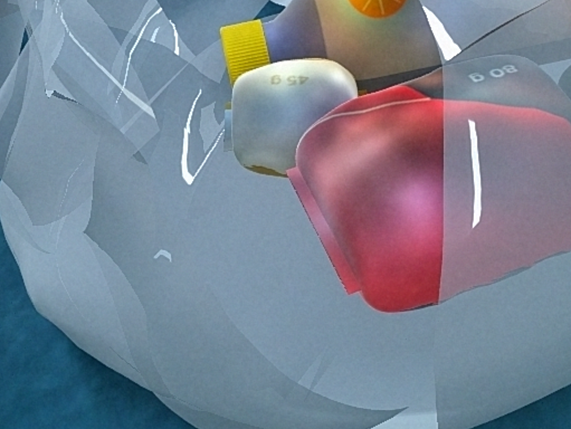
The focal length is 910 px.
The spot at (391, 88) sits 34.1 centimeters from the camera.
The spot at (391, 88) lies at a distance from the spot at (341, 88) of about 2.8 centimeters.
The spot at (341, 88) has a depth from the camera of 36.2 centimeters.
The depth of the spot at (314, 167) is 33.6 centimeters.
